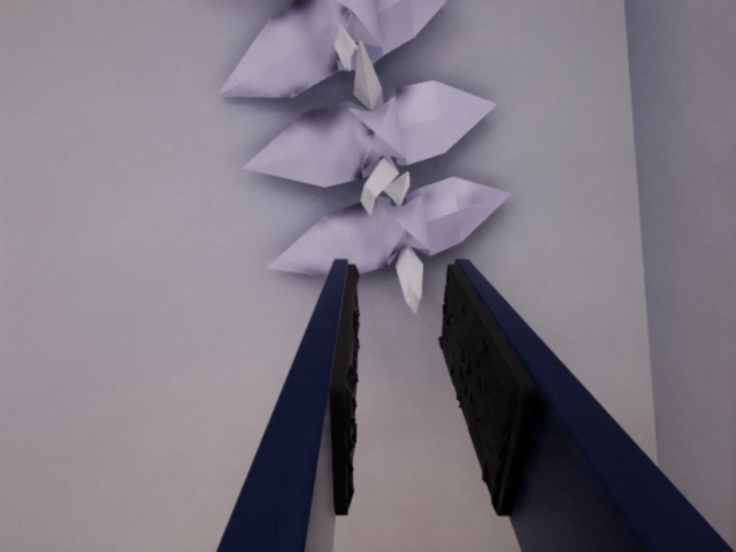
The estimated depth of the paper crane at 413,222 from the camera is 11.5 cm.
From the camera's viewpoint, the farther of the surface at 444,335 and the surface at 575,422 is the surface at 444,335.
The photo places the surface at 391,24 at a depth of 10.7 cm.
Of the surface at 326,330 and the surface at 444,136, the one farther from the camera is the surface at 444,136.
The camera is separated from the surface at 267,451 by 3.9 cm.
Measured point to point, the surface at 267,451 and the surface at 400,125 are 10.0 cm apart.
